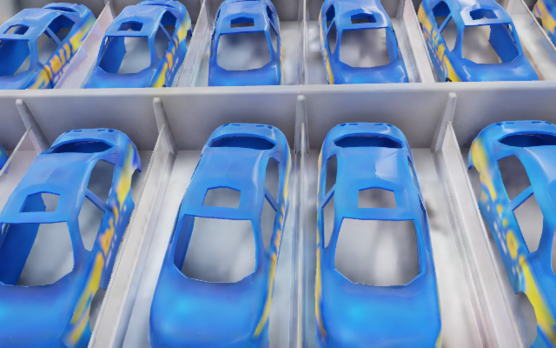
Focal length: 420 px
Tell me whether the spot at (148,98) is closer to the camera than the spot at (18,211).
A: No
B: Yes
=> A
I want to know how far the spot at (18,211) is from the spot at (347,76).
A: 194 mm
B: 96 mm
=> A
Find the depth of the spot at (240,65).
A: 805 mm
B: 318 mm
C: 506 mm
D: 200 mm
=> B
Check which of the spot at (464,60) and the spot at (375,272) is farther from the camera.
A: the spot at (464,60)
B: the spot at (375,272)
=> A
